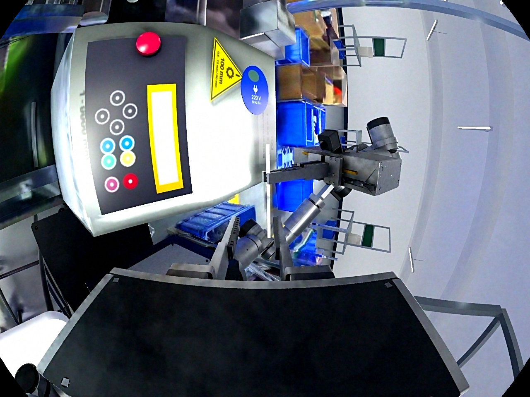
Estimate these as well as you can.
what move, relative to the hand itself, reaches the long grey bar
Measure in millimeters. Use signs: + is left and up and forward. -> (375, 127, 27)
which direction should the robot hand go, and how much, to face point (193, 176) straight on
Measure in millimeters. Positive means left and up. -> (61, 44)
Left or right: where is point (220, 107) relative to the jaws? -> left
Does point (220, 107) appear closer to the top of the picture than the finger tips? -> yes
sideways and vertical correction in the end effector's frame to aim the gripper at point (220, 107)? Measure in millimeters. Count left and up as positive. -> (38, 112)
